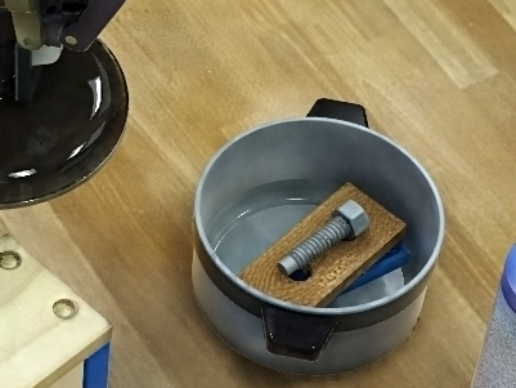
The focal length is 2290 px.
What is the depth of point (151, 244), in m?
1.20
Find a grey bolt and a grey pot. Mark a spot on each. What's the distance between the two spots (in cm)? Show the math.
Grey bolt: at (344, 219), depth ≈ 115.8 cm
Grey pot: at (288, 160), depth ≈ 119.5 cm
Gap across the image ≈ 3.9 cm
Depth gap = 119.5 − 115.8 = 3.7 cm
Total distance = √(gap across the image² + depth gap²) = √(3.9² + 3.7²) = 5.4 cm
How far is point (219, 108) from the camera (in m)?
1.26
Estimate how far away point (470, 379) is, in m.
1.15
